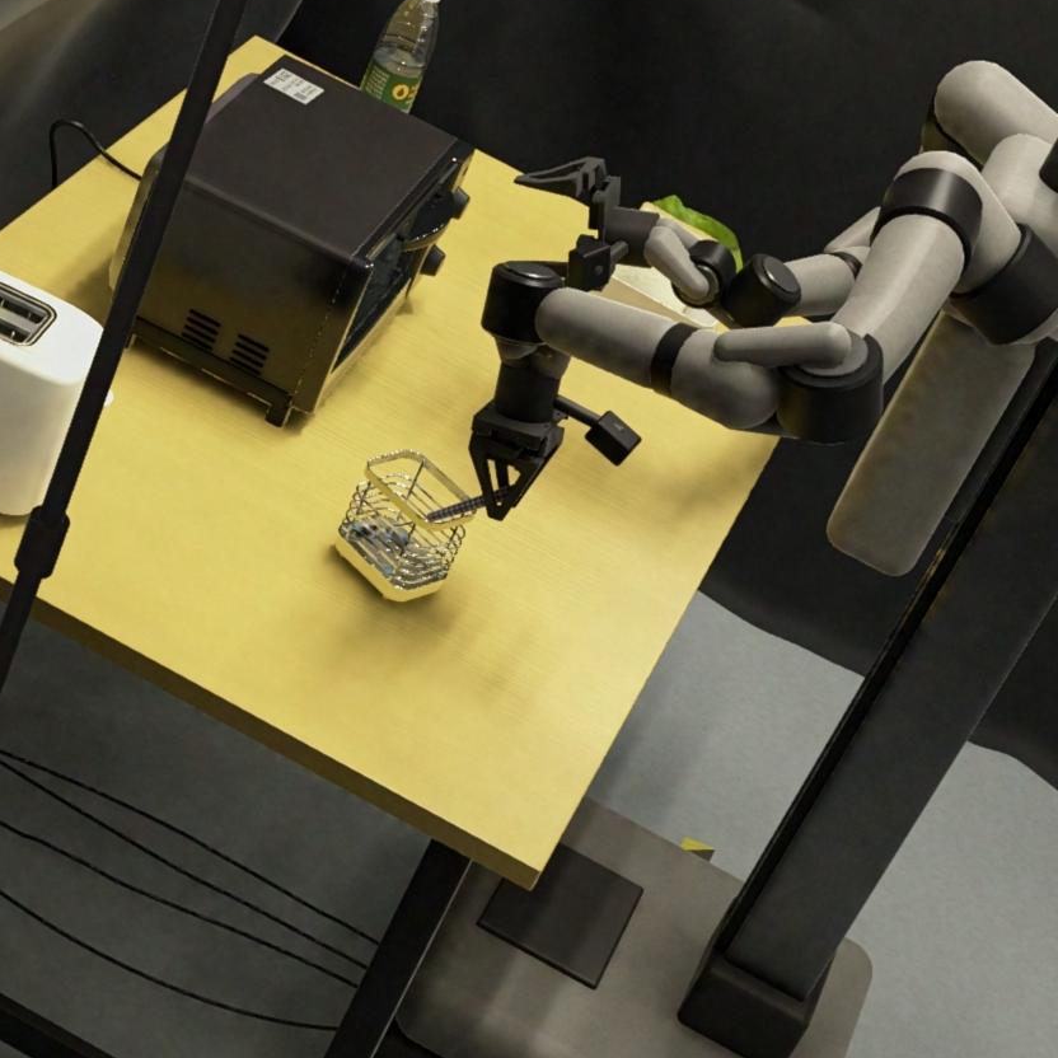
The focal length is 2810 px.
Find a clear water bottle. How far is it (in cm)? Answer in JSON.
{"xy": [402, 51], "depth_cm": 323.4}
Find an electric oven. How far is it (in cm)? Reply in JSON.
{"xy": [303, 265], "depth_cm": 270.0}
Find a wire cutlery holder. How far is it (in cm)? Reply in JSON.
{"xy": [380, 563], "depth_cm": 260.7}
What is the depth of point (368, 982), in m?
2.576
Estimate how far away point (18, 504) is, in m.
2.494
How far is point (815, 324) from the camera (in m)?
2.274
